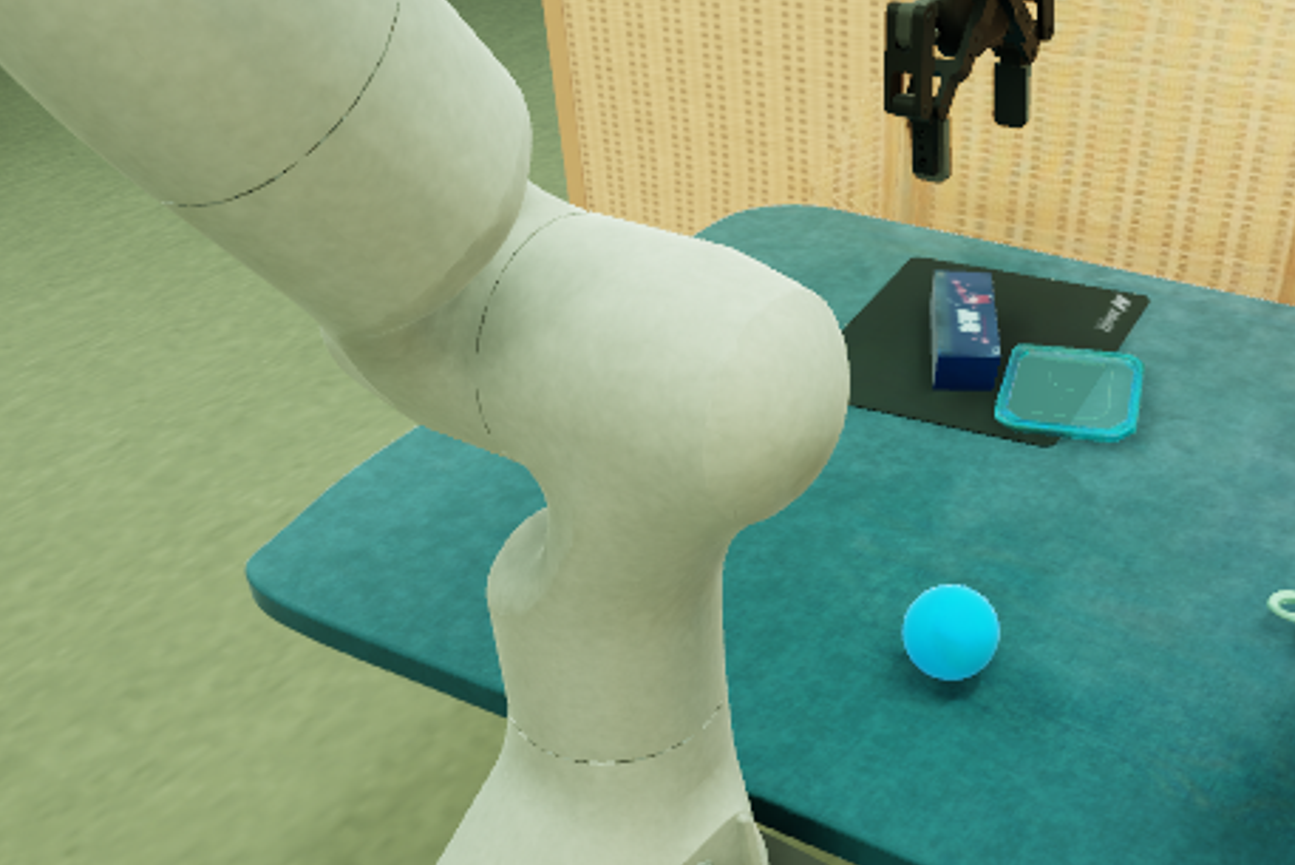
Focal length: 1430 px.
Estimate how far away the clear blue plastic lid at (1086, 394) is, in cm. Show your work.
True size ≈ 11.2 cm
Endpoints: (1003, 385), (1138, 400)
Size in pixels = √((1138 - 1003)² + (400 - 385)²) = 136 px
Distance from the camera = focal length × true size / size in pixels = 1430 × 11.2 / 136 = 117.8 cm
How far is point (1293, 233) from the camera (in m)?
1.413
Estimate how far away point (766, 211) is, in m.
1.586
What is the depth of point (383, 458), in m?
1.213
